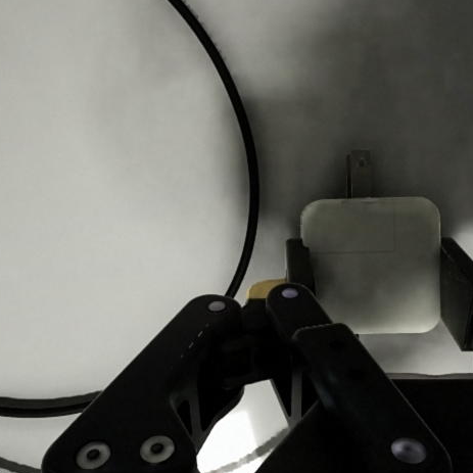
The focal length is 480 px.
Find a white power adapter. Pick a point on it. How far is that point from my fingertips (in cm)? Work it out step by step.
Where the fingertips would meet: pixel (364, 260), depth ≈ 16.9 cm
White power adapter: pixel (366, 277), depth ≈ 15.3 cm
Forward = object depth - fingertip depth = 15.3 - 16.9 = -1.6 cm
Right of the fingertips ≈ -0.3 cm
Down from the fingertips ≈ 0.4 cm
Total distance = sqrt(forward^2 + right^2 + down^2) = sqrt((-1.6)^2 + (-0.3)^2 + 0.4^2) = 1.7 cm
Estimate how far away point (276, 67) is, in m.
0.176
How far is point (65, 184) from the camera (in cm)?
18.4
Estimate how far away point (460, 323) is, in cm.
13.7
